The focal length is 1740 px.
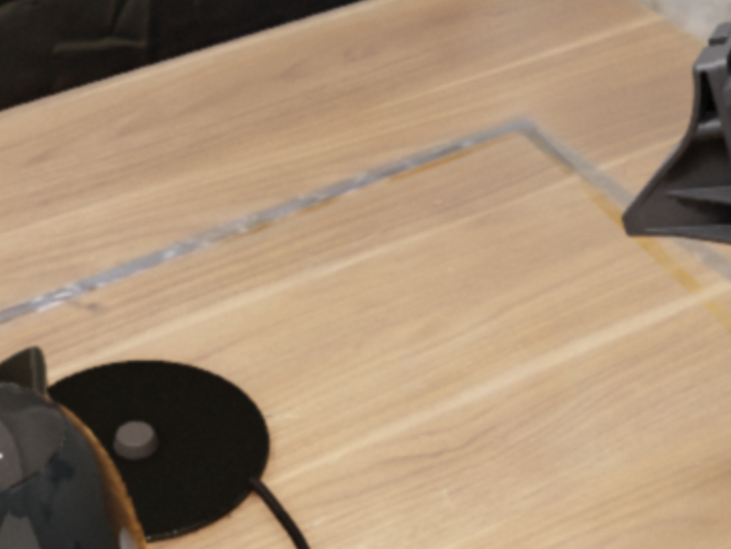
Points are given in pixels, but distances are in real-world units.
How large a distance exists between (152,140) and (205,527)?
1.505ft

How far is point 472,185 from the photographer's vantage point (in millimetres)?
1399

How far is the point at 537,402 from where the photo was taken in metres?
1.186

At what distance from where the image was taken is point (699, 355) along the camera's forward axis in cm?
123.0

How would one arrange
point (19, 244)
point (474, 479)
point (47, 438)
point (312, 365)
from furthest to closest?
point (19, 244)
point (312, 365)
point (474, 479)
point (47, 438)

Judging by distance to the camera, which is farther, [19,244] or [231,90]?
[231,90]

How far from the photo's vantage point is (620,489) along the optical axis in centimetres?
111.9

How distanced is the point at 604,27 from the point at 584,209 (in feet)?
0.987

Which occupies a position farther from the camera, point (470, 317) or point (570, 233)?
point (570, 233)

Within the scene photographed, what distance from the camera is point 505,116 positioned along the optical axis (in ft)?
4.870

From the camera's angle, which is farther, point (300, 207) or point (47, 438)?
point (300, 207)

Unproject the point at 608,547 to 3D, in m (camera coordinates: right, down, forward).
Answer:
(0.150, 0.169, 1.076)

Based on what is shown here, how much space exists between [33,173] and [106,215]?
0.089 meters

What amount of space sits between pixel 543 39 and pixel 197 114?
33.4 centimetres

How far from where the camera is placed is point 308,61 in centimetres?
155.5

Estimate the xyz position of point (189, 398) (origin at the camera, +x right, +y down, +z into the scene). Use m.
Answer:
(-0.119, 0.084, 1.172)

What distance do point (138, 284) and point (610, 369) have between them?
35.0cm

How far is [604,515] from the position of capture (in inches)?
43.27

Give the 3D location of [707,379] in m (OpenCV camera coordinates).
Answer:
(0.235, 0.073, 1.209)

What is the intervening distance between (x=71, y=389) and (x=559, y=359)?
34.0 cm

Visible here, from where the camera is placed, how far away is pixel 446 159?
4.690 feet

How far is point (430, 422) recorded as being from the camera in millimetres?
1167

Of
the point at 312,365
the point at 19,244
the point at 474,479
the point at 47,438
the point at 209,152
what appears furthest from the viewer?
the point at 209,152
